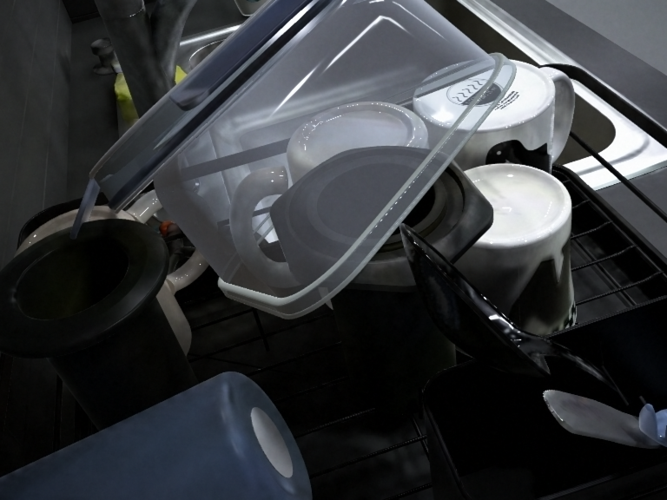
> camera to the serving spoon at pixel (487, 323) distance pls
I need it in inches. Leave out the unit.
7.5
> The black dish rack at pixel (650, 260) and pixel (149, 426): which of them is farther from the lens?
black dish rack at pixel (650, 260)
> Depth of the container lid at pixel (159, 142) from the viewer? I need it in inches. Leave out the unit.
10.5
